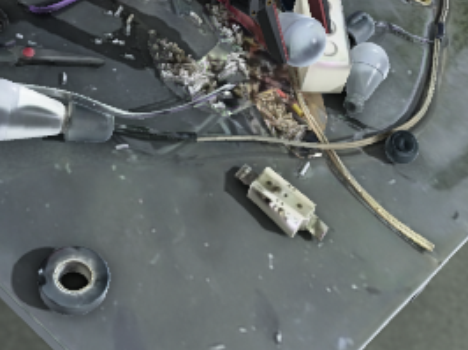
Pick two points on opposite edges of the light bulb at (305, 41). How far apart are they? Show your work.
Physical size ≈ 5.2 cm
Opposite edges: (299, 14), (310, 64)
Size in pixels = √((310 − 299)² + (64 − 14)²) = 51 px
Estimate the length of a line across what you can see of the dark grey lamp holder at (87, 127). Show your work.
Physical size ≈ 8.3 cm
Opposite edges: (67, 120), (149, 128)
Size in pixels = √((149 − 67)² + (128 − 120)²) = 82 px
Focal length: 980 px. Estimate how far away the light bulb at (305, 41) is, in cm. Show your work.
Depth = focal length × physical size ÷ size in pixels = 980 × 5.2 ÷ 51 = 99.9 cm
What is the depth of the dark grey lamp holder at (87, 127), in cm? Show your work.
Depth = focal length × physical size ÷ size in pixels = 980 × 8.3 ÷ 82 = 99.2 cm
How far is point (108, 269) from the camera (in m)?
0.915
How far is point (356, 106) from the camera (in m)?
1.091
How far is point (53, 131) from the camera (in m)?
0.974
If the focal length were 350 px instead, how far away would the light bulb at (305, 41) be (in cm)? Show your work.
Depth = focal length × physical size ÷ size in pixels = 350 × 5.2 ÷ 51 = 35.7 cm
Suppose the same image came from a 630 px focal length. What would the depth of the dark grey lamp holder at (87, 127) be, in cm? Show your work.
Depth = focal length × physical size ÷ size in pixels = 630 × 8.3 ÷ 82 = 63.8 cm
